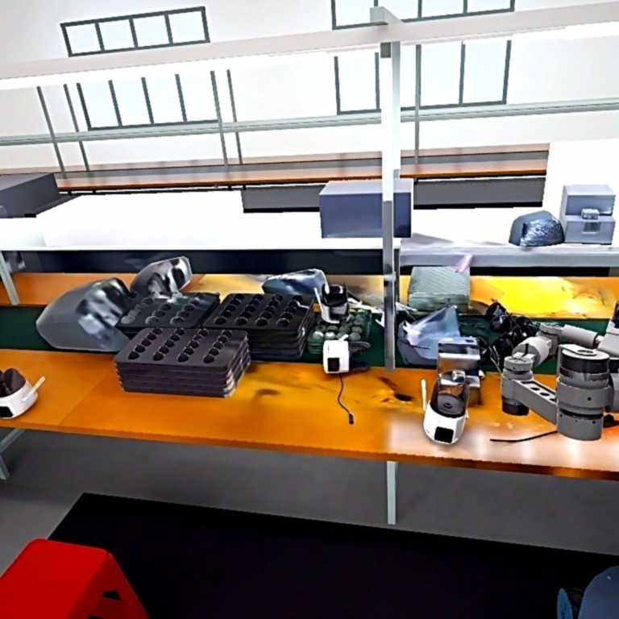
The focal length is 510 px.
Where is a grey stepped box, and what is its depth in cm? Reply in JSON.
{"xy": [595, 218], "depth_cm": 145.3}
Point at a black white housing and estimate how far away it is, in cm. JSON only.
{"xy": [337, 302], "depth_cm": 196.4}
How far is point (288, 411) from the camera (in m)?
1.602
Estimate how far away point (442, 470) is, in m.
2.327
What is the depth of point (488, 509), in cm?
211.1
